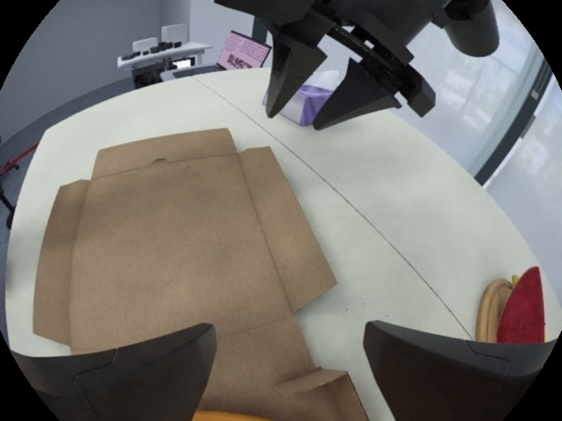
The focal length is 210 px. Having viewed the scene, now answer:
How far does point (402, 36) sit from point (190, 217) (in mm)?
199

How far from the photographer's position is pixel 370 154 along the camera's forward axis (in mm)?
281

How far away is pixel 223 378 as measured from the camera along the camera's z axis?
0.314 feet

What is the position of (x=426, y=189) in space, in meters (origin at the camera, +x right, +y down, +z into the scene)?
(0.213, -0.030, 0.257)

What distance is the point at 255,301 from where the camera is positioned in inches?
5.12

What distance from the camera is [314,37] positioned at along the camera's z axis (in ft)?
0.276

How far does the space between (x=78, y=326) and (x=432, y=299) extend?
0.297 meters

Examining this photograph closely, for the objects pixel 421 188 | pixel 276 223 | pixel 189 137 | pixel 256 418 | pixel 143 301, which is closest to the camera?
pixel 256 418

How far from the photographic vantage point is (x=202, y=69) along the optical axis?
29.99 inches

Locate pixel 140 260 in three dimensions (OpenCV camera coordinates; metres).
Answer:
(-0.105, 0.037, 0.130)

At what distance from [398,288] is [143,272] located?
205 millimetres

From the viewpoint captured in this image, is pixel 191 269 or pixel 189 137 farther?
pixel 189 137

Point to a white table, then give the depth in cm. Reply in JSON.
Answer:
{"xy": [164, 53], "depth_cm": 113.0}

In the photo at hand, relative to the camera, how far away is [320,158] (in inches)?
9.88

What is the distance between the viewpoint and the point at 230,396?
90 mm

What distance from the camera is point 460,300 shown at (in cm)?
15.1

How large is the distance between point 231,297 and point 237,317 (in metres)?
0.014

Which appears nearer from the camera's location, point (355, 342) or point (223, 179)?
point (355, 342)
